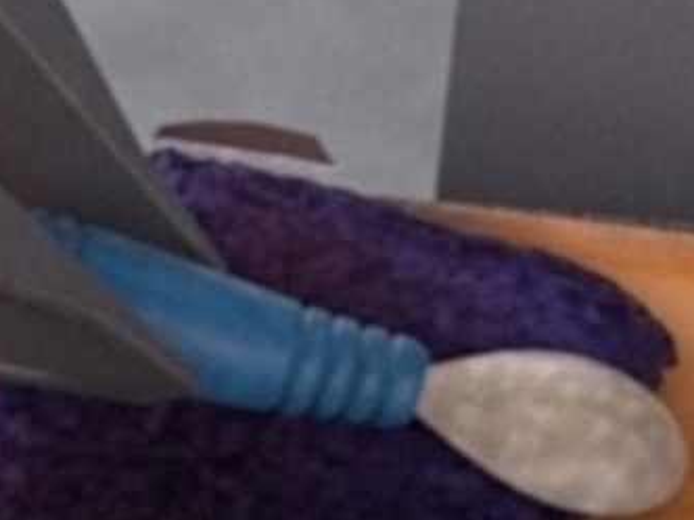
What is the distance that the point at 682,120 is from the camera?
92.7 cm

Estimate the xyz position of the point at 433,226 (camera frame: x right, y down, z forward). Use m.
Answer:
(0.016, -0.006, 0.663)

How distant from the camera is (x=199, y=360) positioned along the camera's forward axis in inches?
24.32

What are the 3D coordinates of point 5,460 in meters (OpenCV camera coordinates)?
(-0.060, 0.035, 0.627)

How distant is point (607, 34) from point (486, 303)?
0.26m

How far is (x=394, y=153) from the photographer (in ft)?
5.34

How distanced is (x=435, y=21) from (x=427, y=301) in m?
1.03

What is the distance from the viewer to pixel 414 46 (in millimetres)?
1665

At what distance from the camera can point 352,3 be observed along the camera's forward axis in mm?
1679

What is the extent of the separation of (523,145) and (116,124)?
1.120 ft

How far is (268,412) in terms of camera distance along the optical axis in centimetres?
63.7

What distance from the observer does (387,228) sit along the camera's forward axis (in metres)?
0.66

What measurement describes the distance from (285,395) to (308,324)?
0.01 meters

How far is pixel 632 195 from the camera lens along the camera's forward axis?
3.133 feet

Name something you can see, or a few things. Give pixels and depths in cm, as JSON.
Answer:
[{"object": "spoon", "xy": [233, 339], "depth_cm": 61.9}]
